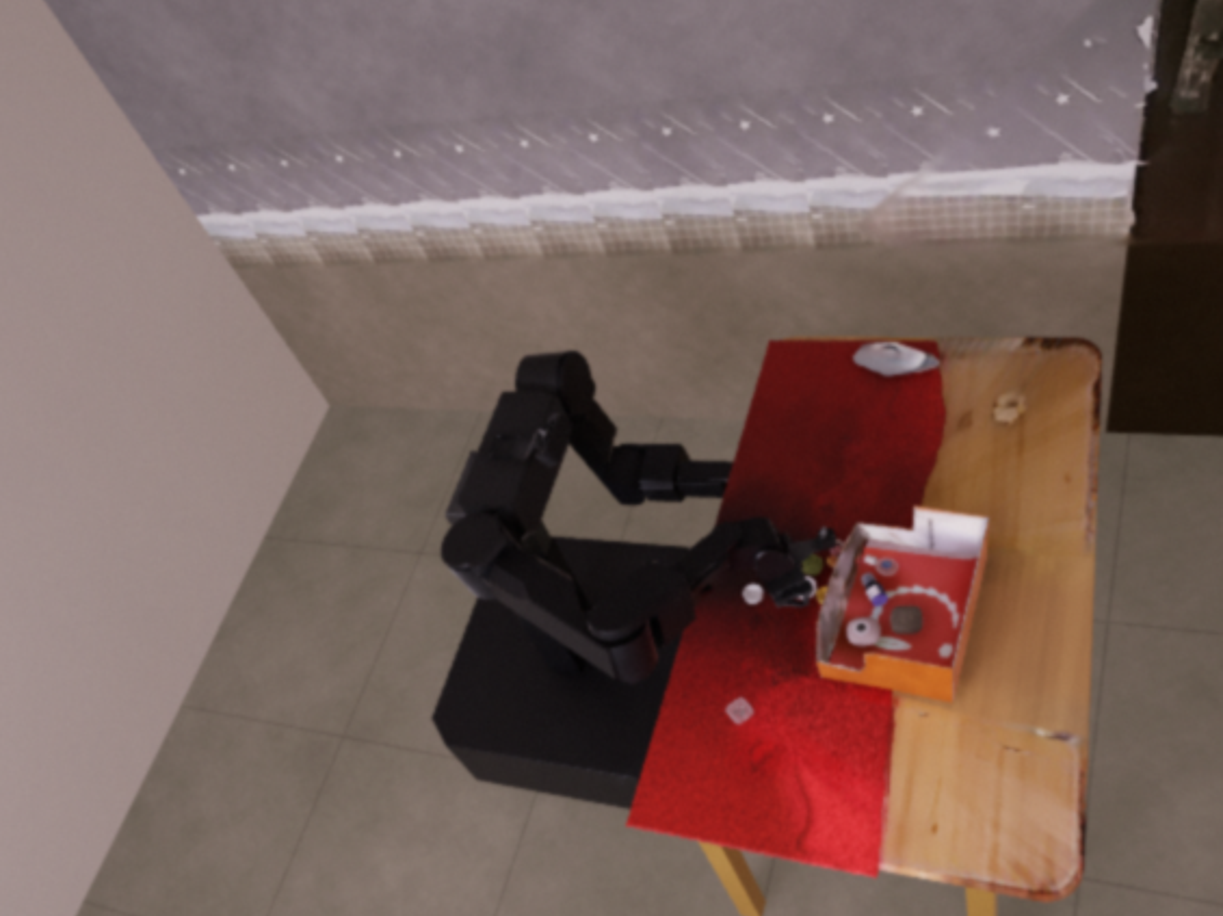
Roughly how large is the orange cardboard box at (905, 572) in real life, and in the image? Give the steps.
Actual span ≈ 31.1 cm
Opposite edges: (882, 688), (918, 507)
Span in pixels = √((918 − 882)² + (688 − 507)²) = 185 px
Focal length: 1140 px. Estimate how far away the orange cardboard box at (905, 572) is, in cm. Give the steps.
Depth = focal length × actual span / span in pixels = 1140 × 31.1 / 185 = 191.6 cm
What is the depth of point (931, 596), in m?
1.93
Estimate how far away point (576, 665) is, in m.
2.63
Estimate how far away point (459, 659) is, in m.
2.81
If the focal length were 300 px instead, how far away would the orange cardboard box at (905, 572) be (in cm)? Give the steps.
Depth = focal length × actual span / span in pixels = 300 × 31.1 / 185 = 50.4 cm
